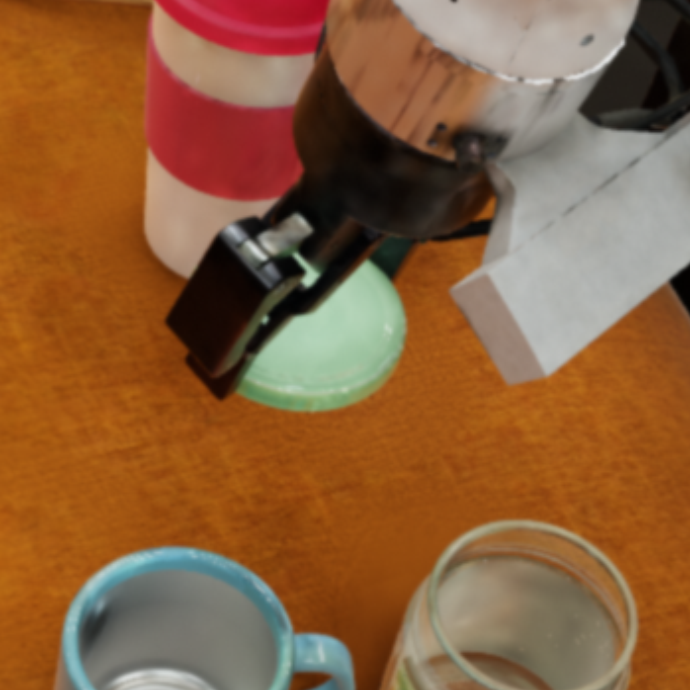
What's the z-distance of the spot at pixel (366,420) from the camera? Use centimeters.
Answer: 107.5
I'd like the distance from the camera to the spot at pixel (281,467). Use centimeters.
Answer: 105.0
Check: the spot at pixel (503,477) nearer than 200 cm to camera?
Answer: yes
